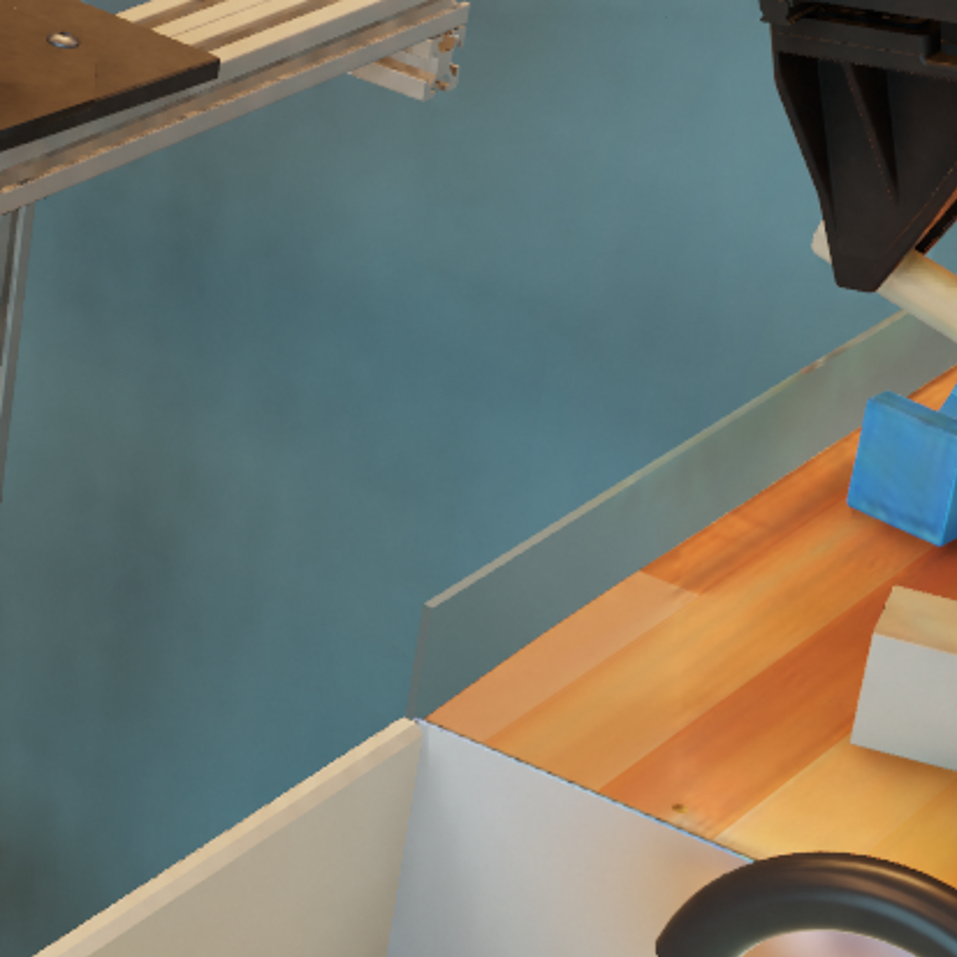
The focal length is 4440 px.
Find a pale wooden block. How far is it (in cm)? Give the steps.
Position in the image: (932, 714)
Edge pixels: (906, 757), (946, 598)
Size in pixels = sqrt((946 - 906)^2 + (757 - 598)^2) = 164 px
Real size ≈ 4.0 cm
Distance = focal length * real size / size in pixels = 4440 * 4.0 / 164 = 108.3 cm
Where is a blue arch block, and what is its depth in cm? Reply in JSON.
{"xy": [932, 466], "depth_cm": 115.1}
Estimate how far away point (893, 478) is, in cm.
115.9
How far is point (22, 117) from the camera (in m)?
1.126
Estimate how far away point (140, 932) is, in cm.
93.4
